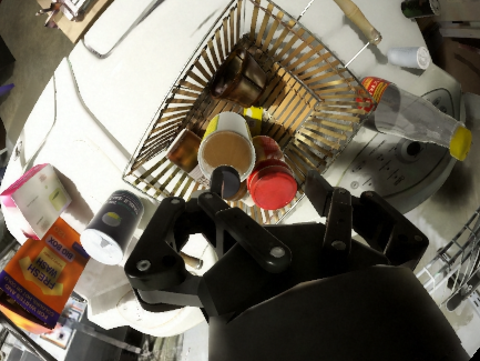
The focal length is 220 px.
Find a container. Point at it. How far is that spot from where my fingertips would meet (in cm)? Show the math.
Where the fingertips would meet: pixel (264, 177), depth ≈ 17.4 cm
Container: pixel (222, 132), depth ≈ 24.7 cm
Forward = object depth - fingertip depth = 24.7 - 17.4 = 7.3 cm
Right of the fingertips ≈ -3.5 cm
Down from the fingertips ≈ -4.3 cm
Total distance = √(forward² + right² + down²) = √(7.3² + (-3.5)² + (-4.3)²) = 9.2 cm
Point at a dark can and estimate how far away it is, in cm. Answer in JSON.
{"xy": [105, 229], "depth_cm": 31.0}
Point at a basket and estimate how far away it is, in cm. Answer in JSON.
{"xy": [366, 29], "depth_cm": 20.4}
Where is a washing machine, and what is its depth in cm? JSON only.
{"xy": [20, 158], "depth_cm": 44.4}
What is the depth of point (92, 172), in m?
0.41
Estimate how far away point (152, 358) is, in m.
0.70
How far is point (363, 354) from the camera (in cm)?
2.1
